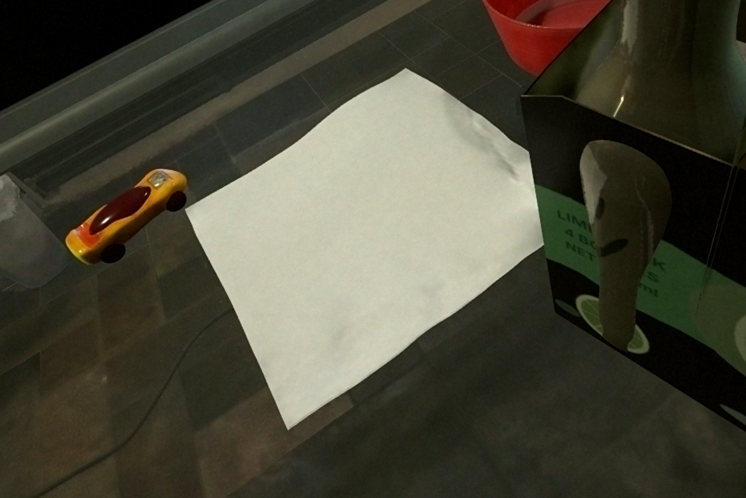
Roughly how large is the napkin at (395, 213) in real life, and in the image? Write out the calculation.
Physical size ≈ 16.4 cm
Opposite edges: (238, 318), (508, 139)
Size in the image = √((508 - 238)² + (318 - 139)²) = 324 px
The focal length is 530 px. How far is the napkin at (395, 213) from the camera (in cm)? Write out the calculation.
Depth = focal length × physical size / size in the image = 530 × 16.4 / 324 = 26.8 cm
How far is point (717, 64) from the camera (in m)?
0.12
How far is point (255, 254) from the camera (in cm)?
27.8
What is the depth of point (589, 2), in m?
0.35
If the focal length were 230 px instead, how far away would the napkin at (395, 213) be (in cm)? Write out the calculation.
Depth = focal length × physical size / size in the image = 230 × 16.4 / 324 = 11.6 cm
